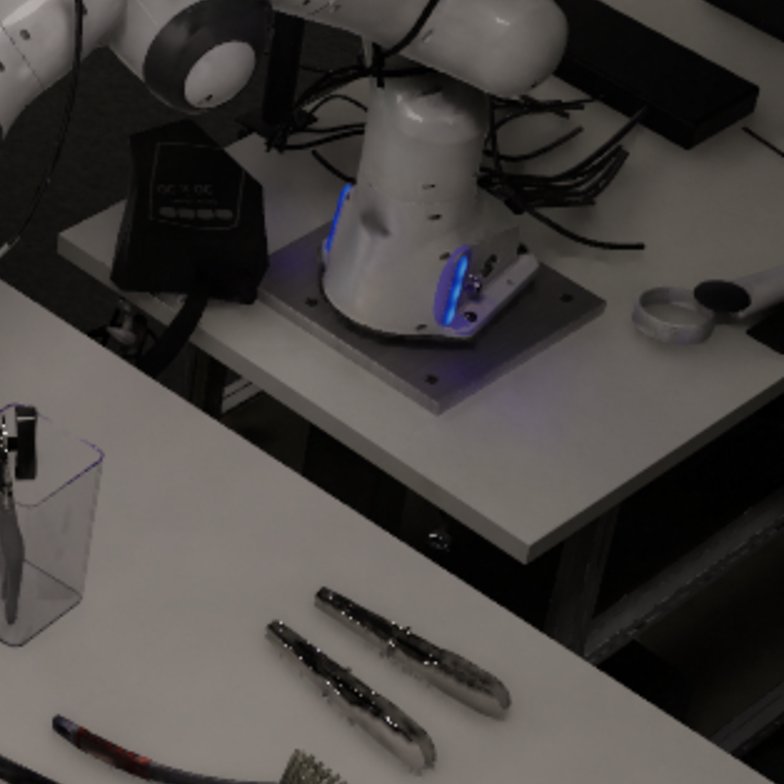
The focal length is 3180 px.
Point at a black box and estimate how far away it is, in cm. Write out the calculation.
Location: (171, 186)
Endpoints: (117, 242), (269, 262)
Size in pixels = √((269 − 117)² + (262 − 242)²) = 153 px
True size ≈ 14.9 cm
Distance = focal length × true size / size in pixels = 3180 × 14.9 / 153 = 309.7 cm
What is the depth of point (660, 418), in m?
2.992
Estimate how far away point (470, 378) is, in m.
2.997
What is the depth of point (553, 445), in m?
2.950
